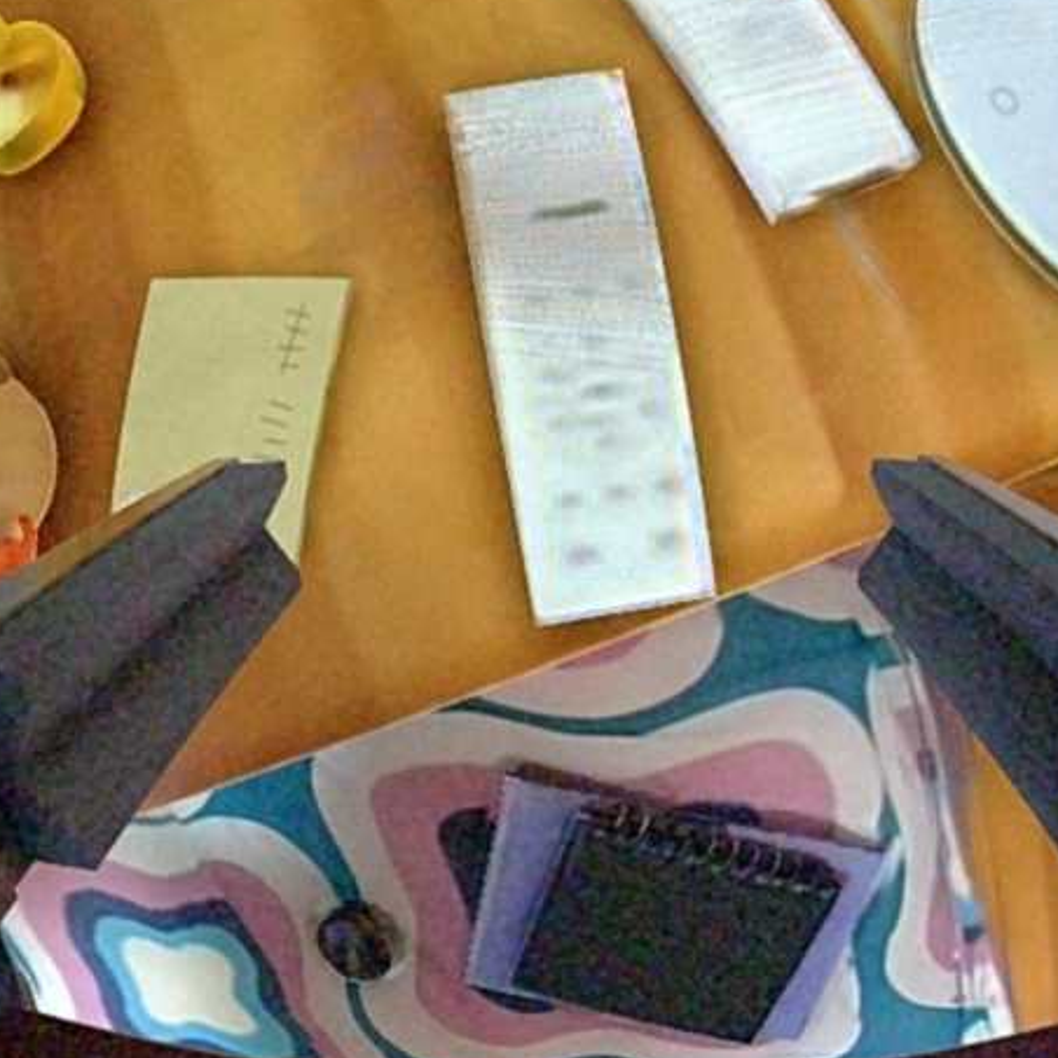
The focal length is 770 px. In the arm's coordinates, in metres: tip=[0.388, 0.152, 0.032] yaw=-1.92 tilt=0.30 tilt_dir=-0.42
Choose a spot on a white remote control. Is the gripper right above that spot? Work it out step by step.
White remote control: pixel (602, 345)
Going straight down, the gripper lands at: (572, 495)
Error right in the image ≈ 0.008 m
Error up in the image ≈ 0.035 m
Image right, in the arm's axes = (cos(yaw), sin(yaw)) = (cos(-1.92), sin(-1.92)) = (-0.342, -0.940)
Image up, in the arm's axes = (-sin(yaw), cos(yaw)) = (0.940, -0.342)
Move = error right · image right + error up · image up = 0.008 · (-0.342, -0.940) + 0.035 · (0.940, -0.342) = (0.030, -0.019) m
Goal = tip + move = (0.388, 0.152) + (0.030, -0.019) = (0.418, 0.133) m
Length of the move = √(0.030² + (-0.019)²) = 0.036 m
Lined up (within 0.02 m)? 0.036 ≥ 0.02, so no
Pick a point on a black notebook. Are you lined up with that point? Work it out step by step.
Black notebook: pixel (689, 928)
Going straight down, the gripper lands at: (572, 495)
Error right in the image ≈ 0.066 m
Error up in the image ≈ -0.228 m
Image right, in the arm's axes = (cos(yaw), sin(yaw)) = (cos(-1.92), sin(-1.92)) = (-0.342, -0.940)
Image up, in the arm's axes = (-sin(yaw), cos(yaw)) = (0.940, -0.342)
Move = error right · image right + error up · image up = 0.066 · (-0.342, -0.940) + (-0.228) · (0.940, -0.342) = (-0.237, 0.016) m
Goal = tip + move = (0.388, 0.152) + (-0.237, 0.016) = (0.151, 0.168) m
Length of the move = √((-0.237)² + 0.016²) = 0.238 m
Lined up (within 0.02 m)? 0.238 ≥ 0.02, so no
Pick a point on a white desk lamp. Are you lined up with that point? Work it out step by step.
White desk lamp: pixel (1000, 12)
Going straight down, the gripper lands at: (572, 495)
Error right in the image ≈ 0.129 m
Error up in the image ≈ 0.149 m
Image right, in the arm's axes = (cos(yaw), sin(yaw)) = (cos(-1.92), sin(-1.92)) = (-0.342, -0.940)
Image up, in the arm's axes = (-sin(yaw), cos(yaw)) = (0.940, -0.342)
Move = error right · image right + error up · image up = 0.129 · (-0.342, -0.940) + 0.149 · (0.940, -0.342) = (0.096, -0.172) m
Goal = tip + move = (0.388, 0.152) + (0.096, -0.172) = (0.484, -0.020) m
Length of the move = √(0.096² + (-0.172)²) = 0.197 m
Lined up (within 0.02 m)? 0.197 ≥ 0.02, so no
